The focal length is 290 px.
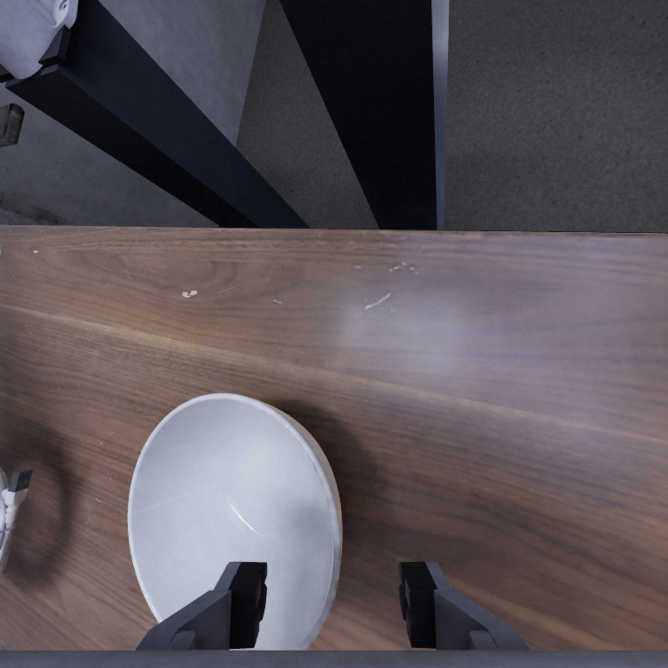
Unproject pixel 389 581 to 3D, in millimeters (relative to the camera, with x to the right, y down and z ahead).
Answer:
(35, 159, 186)

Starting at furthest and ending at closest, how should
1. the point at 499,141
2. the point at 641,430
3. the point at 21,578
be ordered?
the point at 499,141 → the point at 21,578 → the point at 641,430

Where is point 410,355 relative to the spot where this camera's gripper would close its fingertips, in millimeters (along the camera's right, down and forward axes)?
(53, -83, 81)

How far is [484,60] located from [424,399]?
4.751 ft

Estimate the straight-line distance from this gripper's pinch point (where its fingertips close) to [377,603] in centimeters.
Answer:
10.8

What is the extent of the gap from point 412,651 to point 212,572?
0.585ft

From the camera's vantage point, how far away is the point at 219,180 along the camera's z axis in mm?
698

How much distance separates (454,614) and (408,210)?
65.8 cm

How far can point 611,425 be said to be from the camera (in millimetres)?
157

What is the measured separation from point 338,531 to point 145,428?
0.225 meters

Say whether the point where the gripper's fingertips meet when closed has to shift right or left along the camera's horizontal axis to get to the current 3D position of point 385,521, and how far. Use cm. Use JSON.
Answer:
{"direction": "right", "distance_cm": 3.4}

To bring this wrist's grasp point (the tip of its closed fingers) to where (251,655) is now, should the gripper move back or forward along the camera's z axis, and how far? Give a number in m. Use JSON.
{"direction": "back", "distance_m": 0.049}

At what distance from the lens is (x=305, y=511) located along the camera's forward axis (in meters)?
0.201

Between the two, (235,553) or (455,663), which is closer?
(455,663)

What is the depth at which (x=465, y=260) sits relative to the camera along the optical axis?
191mm

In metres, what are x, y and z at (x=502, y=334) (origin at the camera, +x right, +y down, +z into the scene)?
(0.104, 0.000, 0.179)

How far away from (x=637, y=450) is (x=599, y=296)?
0.276 feet

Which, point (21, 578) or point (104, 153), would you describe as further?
point (104, 153)

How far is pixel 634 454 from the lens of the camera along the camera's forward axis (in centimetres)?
15.2

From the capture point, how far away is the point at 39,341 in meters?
0.346

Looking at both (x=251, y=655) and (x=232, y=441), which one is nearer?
(x=251, y=655)

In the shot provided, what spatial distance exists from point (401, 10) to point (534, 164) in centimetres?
95.8

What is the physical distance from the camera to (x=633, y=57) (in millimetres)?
906

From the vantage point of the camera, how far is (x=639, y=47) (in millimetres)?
903

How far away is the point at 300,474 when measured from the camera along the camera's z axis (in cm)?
20.5

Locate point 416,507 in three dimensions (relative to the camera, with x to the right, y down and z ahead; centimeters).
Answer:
(5.3, 11.1, 18.5)

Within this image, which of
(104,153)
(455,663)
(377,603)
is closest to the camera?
(455,663)
